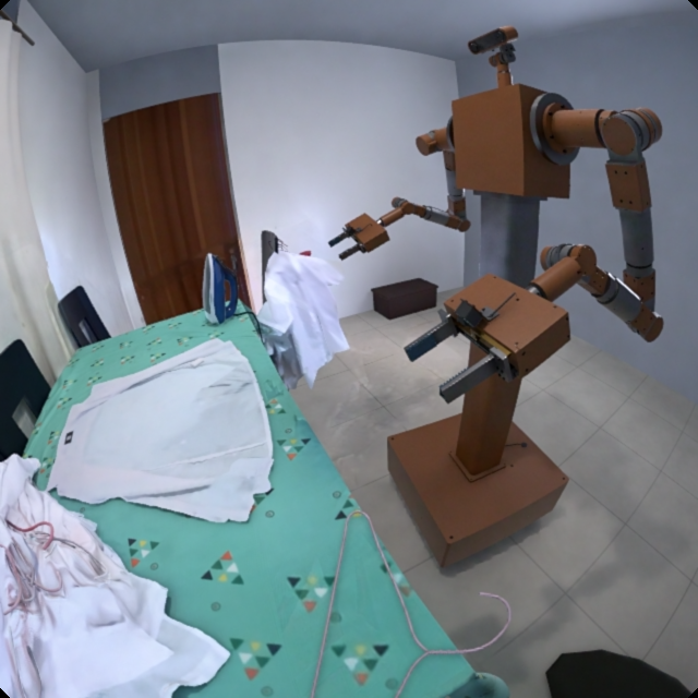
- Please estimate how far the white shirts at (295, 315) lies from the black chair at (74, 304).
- 111.9 cm.
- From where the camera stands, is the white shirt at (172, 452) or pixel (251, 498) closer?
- Pixel (251, 498).
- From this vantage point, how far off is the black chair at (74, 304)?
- 123.8 cm.
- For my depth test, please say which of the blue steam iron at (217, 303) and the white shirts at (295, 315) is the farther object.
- The white shirts.
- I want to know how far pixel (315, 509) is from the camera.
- 47.5 cm.
